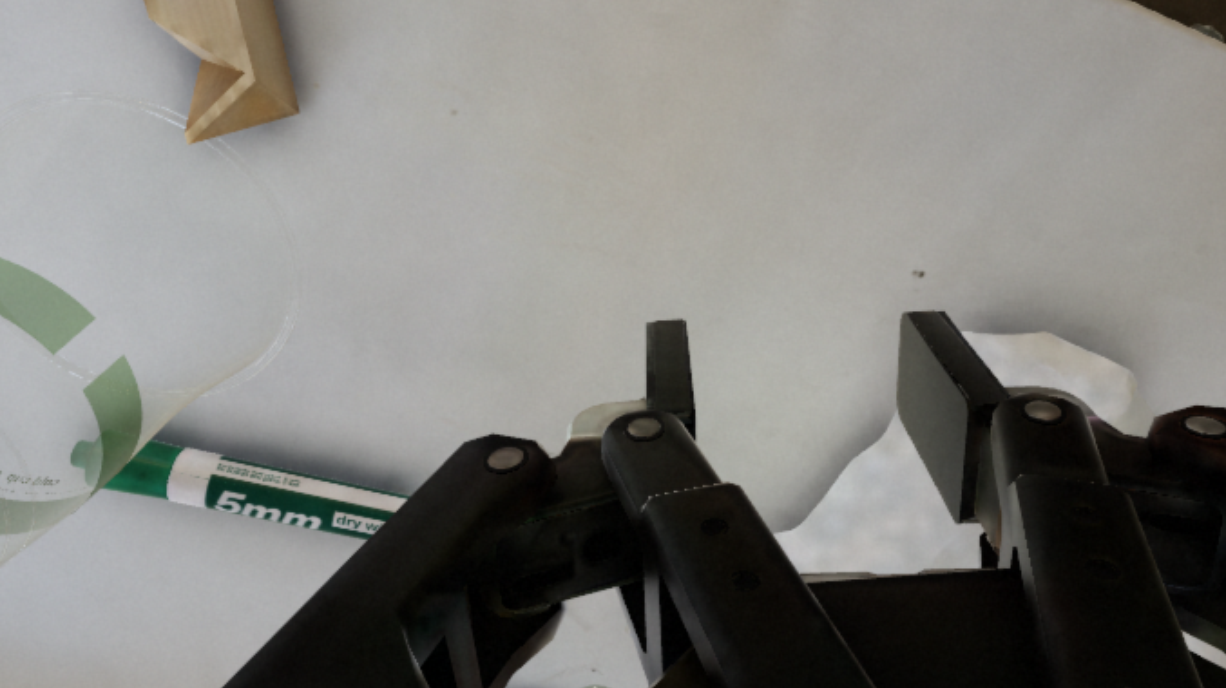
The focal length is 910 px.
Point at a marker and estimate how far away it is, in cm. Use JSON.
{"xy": [192, 478], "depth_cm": 27.8}
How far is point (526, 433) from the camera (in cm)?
28.8
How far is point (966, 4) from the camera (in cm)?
22.4
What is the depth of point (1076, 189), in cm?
24.7
